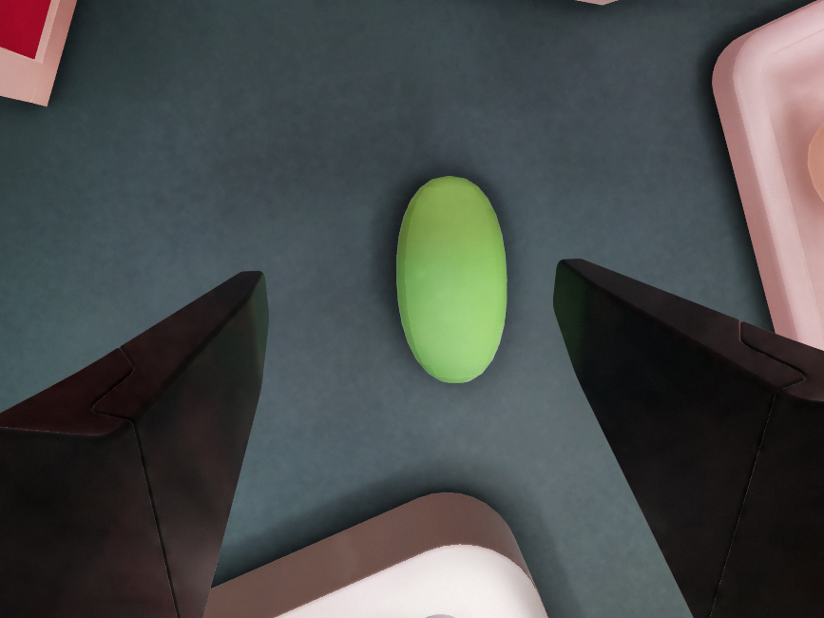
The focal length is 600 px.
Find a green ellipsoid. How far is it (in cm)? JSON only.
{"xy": [454, 325], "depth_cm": 16.9}
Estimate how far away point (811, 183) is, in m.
0.18
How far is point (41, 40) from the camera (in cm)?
17.6
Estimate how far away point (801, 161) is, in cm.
18.5
